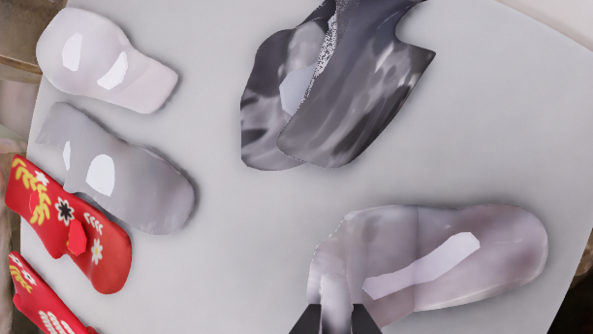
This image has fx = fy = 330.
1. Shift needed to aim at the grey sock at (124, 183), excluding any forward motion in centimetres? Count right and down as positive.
-13.5, -0.8
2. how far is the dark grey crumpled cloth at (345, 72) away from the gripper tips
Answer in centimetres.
11.8
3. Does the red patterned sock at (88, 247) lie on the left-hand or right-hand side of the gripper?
left
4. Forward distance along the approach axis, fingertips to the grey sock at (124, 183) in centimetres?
8.8
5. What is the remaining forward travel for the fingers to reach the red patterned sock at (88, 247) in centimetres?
8.0
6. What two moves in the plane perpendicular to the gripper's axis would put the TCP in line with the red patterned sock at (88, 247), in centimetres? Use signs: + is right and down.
-18.2, 3.9
